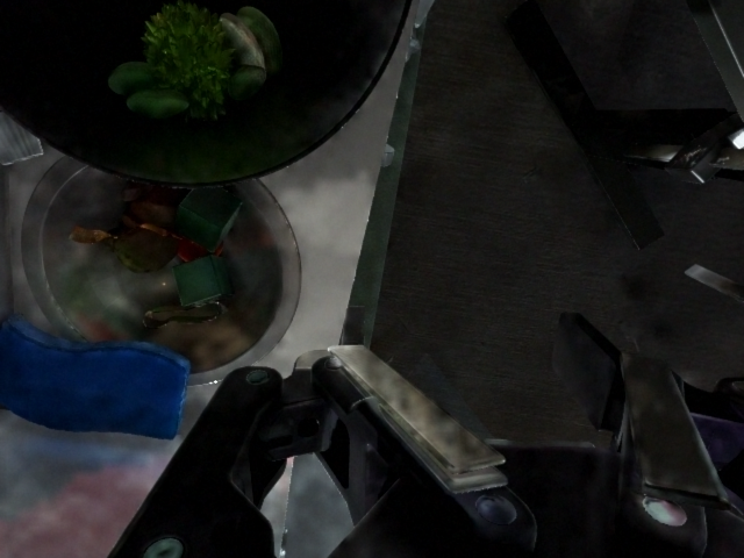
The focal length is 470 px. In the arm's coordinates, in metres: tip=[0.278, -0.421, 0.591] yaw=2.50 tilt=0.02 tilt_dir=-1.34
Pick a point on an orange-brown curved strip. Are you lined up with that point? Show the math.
Orange-brown curved strip: pixel (95, 237)
Where the gripper would land: (396, 165)
Gap right in the picture ≈ -0.207 m
Gap up in the picture ≈ -0.009 m
Picture right, in the arm's axes = (cos(yaw), sin(yaw)) = (cos(2.50), sin(2.50)) = (-0.801, 0.598)
Picture up, in the arm's axes = (-sin(yaw), cos(yaw)) = (-0.598, -0.801)
Move = gap right × picture right + gap up × picture up = -0.207 × (-0.801, 0.598) + (-0.009) × (-0.598, -0.801) = (0.171, -0.117) m
New position = tip + move = (0.278, -0.421) + (0.171, -0.117) = (0.449, -0.538) m
Length of the move = √(0.171² + (-0.117)²) = 0.207 m
Lined up (within 0.02 m)? 0.207 ≥ 0.02, so no
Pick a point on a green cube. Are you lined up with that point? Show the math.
Green cube: pixel (204, 284)
Where the gripper would land: (396, 165)
Gap right in the picture ≈ -0.148 m
Gap up in the picture ≈ -0.044 m
Picture right, in the arm's axes = (cos(yaw), sin(yaw)) = (cos(2.50), sin(2.50)) = (-0.801, 0.598)
Picture up, in the arm's axes = (-sin(yaw), cos(yaw)) = (-0.598, -0.801)
Move = gap right × picture right + gap up × picture up = -0.148 × (-0.801, 0.598) + (-0.044) × (-0.598, -0.801) = (0.145, -0.053) m
New position = tip + move = (0.278, -0.421) + (0.145, -0.053) = (0.423, -0.474) m
Length of the move = √(0.145² + (-0.053)²) = 0.154 m
Lined up (within 0.02 m)? 0.154 ≥ 0.02, so no
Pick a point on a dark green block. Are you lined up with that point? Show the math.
Dark green block: pixel (214, 222)
Where the gripper would land: (396, 165)
Gap right in the picture ≈ -0.132 m
Gap up in the picture ≈ 0.003 m
Picture right, in the arm's axes = (cos(yaw), sin(yaw)) = (cos(2.50), sin(2.50)) = (-0.801, 0.598)
Picture up, in the arm's axes = (-sin(yaw), cos(yaw)) = (-0.598, -0.801)
Move = gap right × picture right + gap up × picture up = -0.132 × (-0.801, 0.598) + 0.003 × (-0.598, -0.801) = (0.104, -0.081) m
New position = tip + move = (0.278, -0.421) + (0.104, -0.081) = (0.382, -0.502) m
Length of the move = √(0.104² + (-0.081)²) = 0.132 m
Lined up (within 0.02 m)? 0.132 ≥ 0.02, so no
